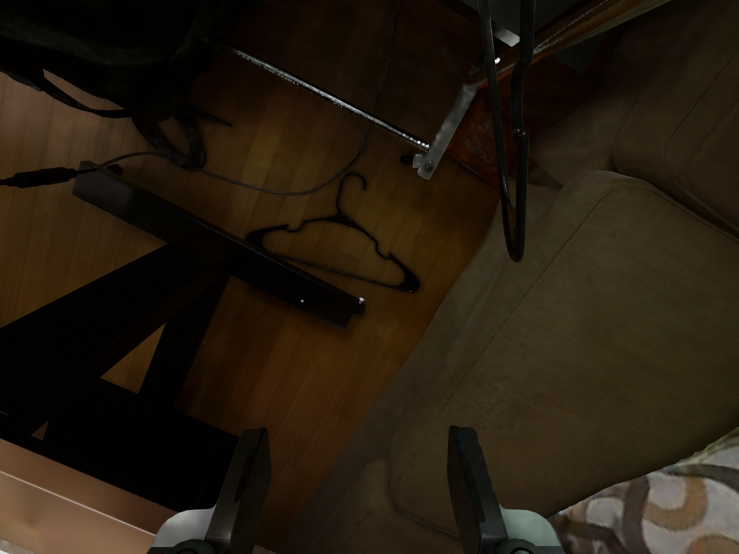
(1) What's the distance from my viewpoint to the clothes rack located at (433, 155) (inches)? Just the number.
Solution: 31.6
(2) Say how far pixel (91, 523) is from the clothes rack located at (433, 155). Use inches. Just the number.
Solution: 27.6
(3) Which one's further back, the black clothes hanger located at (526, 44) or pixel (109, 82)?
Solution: pixel (109, 82)
